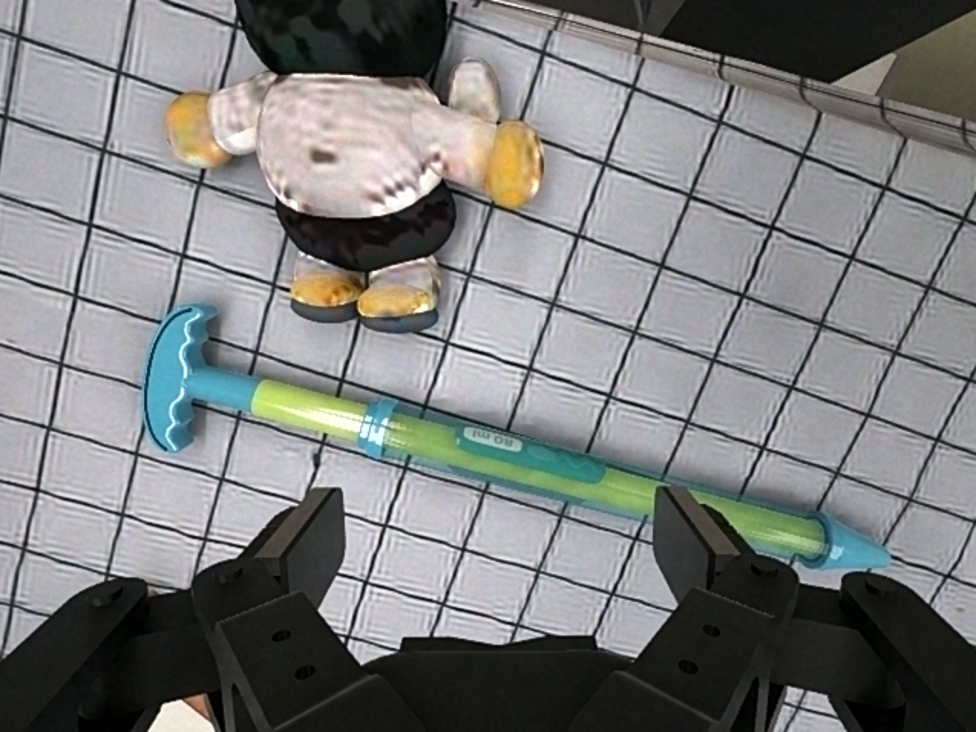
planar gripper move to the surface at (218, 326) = 15cm to the left / 4cm up
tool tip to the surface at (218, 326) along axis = 14cm
